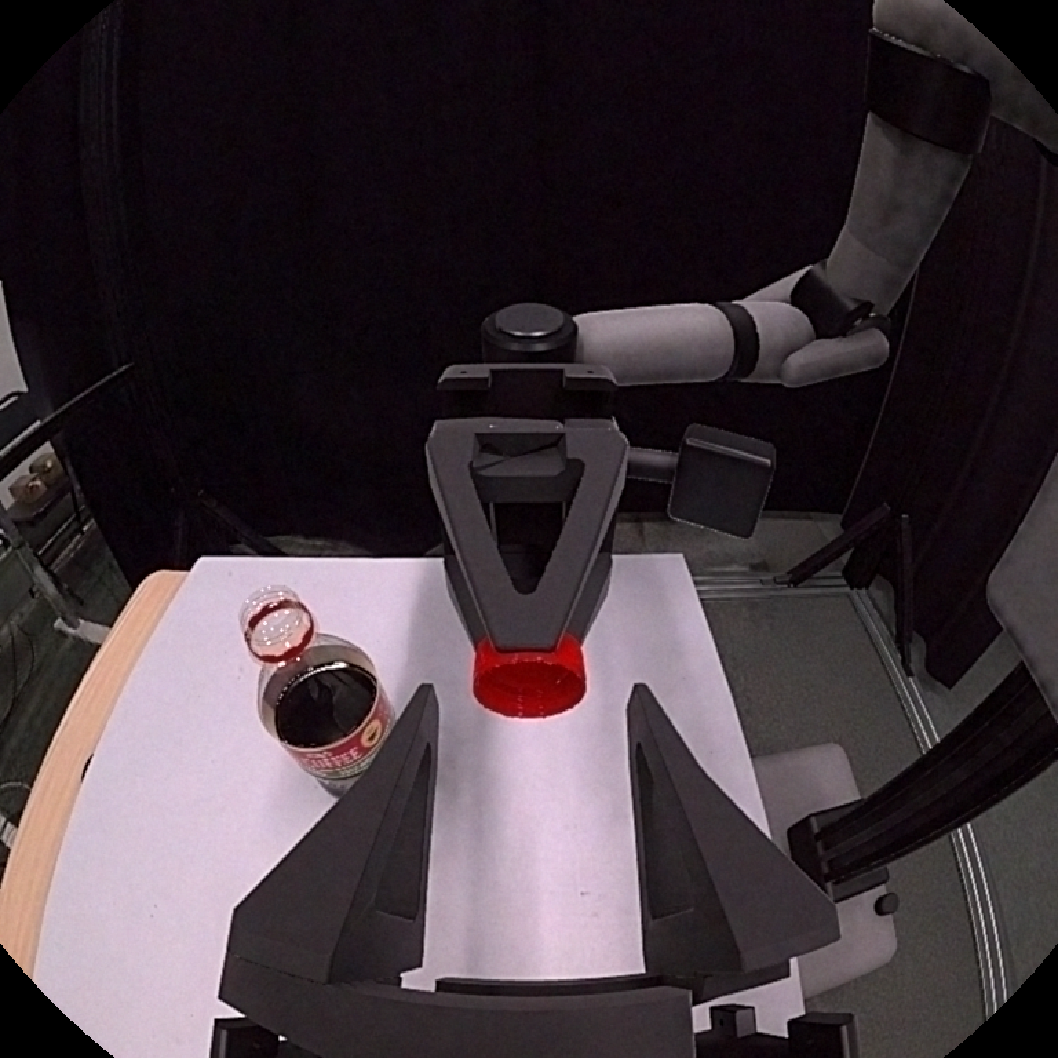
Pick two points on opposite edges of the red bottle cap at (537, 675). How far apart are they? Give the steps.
Actual size ≈ 2.9 cm
Edge pixels: (472, 680), (586, 673)
Apparent size = √((586 - 472)² + (680 - 673)²) = 114 px
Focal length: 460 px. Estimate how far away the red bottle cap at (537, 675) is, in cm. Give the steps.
Distance = focal length × actual size / apparent size = 460 × 2.9 / 114 = 11.7 cm
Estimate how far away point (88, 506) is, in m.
0.817
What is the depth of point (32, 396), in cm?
59.5
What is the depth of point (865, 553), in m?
1.178
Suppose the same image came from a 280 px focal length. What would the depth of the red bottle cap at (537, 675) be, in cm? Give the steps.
Distance = focal length × actual size / apparent size = 280 × 2.9 / 114 = 7.1 cm
